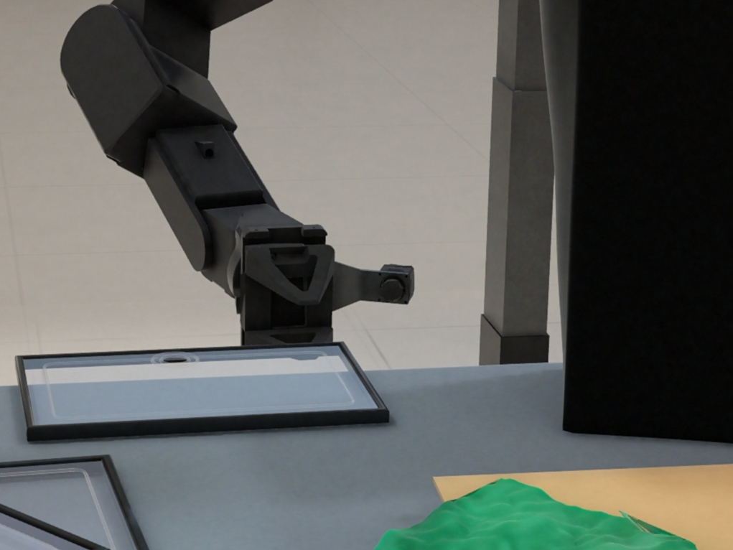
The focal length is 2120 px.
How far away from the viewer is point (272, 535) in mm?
1211

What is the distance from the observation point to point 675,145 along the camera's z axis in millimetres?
1343

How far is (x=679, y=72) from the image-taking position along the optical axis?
4.382 ft

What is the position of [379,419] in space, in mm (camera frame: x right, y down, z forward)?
(8, 95, 1391)

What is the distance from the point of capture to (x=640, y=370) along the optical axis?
1371 mm

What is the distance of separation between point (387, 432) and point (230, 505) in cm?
16.1

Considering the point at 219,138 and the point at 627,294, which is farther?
the point at 219,138

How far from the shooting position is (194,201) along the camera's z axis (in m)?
1.755

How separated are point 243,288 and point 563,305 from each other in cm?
32.3

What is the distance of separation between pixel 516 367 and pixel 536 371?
1.6cm

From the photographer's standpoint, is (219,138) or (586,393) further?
(219,138)

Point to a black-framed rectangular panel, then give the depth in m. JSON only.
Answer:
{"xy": [112, 397], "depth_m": 1.408}

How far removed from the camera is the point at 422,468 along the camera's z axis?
4.325ft

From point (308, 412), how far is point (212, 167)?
0.454 m

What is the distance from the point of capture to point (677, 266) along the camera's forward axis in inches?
53.47

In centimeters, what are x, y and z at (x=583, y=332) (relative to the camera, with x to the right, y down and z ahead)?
(14.0, 3.7, 136.7)

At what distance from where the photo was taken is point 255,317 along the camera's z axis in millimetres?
1609

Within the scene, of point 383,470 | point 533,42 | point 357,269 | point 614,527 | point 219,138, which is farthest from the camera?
point 533,42
